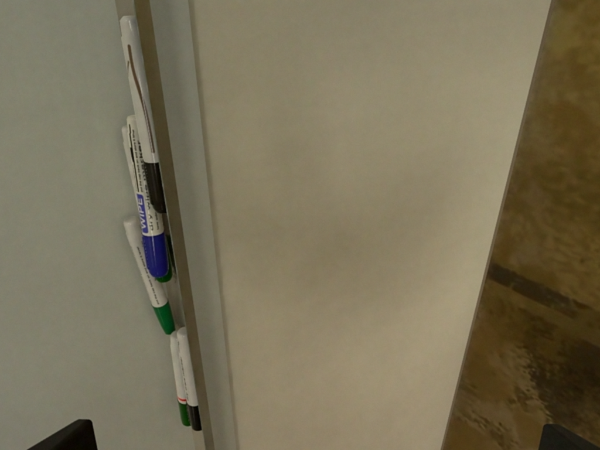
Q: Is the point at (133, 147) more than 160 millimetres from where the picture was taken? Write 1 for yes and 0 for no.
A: 1
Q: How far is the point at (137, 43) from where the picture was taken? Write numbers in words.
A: three hundred nine millimetres
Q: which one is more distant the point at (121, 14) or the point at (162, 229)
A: the point at (162, 229)
